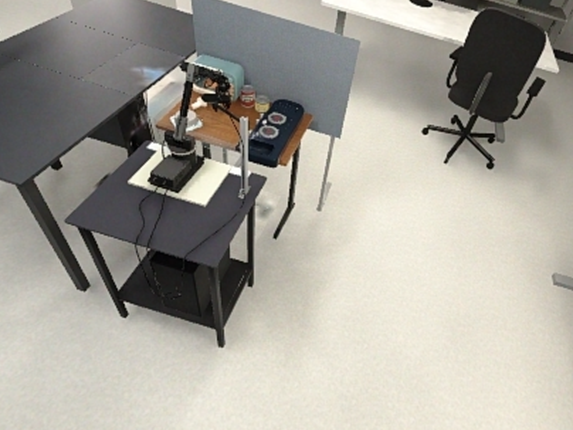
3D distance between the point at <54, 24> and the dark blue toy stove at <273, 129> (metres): 1.31
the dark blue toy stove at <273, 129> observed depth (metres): 1.79
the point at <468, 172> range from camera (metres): 2.83
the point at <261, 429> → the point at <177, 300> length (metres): 0.63
